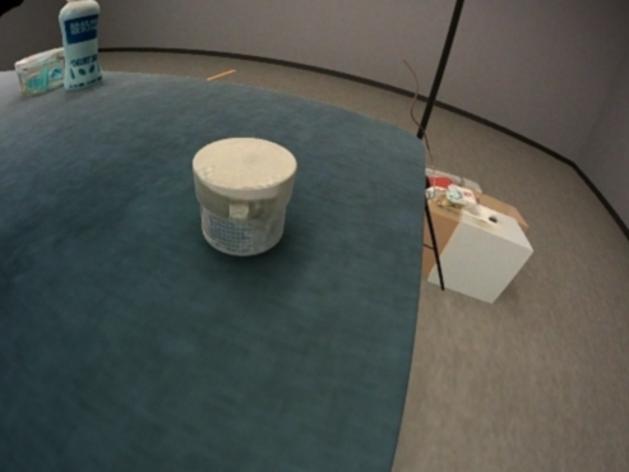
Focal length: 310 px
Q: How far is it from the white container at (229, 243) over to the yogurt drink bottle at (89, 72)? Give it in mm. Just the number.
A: 439
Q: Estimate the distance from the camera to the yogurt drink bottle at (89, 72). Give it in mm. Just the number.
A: 345
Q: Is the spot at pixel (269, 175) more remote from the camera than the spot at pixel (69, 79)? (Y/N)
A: N
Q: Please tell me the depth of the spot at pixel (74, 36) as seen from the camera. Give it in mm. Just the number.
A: 292
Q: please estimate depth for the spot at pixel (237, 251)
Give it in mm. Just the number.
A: 164
